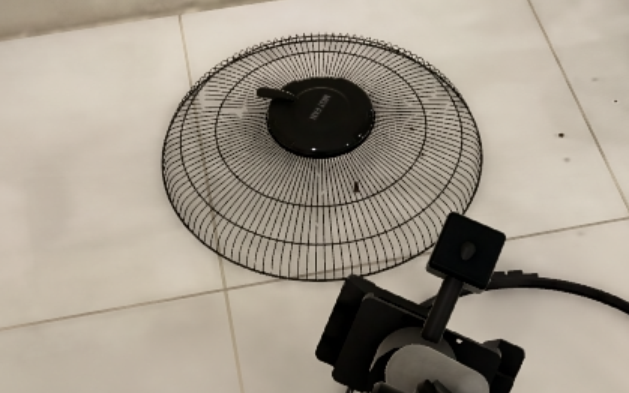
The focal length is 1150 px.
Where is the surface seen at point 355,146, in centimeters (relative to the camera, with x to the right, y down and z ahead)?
(3.8, -4.8, 108.7)

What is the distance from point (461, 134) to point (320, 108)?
0.142 metres

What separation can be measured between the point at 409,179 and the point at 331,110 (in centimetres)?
10.2

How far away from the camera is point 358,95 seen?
43.96 inches

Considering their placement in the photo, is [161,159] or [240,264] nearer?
[240,264]

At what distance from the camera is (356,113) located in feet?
3.613

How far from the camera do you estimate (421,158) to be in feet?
3.576

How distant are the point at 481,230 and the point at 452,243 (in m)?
0.021

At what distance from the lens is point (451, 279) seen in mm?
760

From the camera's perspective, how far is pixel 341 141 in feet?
3.542

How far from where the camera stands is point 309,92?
111.7cm

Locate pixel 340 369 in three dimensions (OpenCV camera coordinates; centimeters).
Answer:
(1.8, 11.9, 80.0)

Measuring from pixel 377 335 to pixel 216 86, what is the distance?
449mm

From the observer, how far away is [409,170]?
42.54 inches

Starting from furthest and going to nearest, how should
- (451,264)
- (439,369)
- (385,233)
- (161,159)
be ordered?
(161,159) > (385,233) > (451,264) > (439,369)

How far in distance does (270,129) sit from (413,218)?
0.532ft

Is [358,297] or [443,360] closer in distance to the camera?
[443,360]

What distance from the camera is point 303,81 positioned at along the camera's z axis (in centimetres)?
113.1

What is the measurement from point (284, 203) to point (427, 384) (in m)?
0.398

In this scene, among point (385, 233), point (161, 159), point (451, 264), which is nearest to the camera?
point (451, 264)

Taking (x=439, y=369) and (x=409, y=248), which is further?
(x=409, y=248)

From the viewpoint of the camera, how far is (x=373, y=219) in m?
1.052

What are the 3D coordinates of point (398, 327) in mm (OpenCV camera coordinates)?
(57, 89, 788)
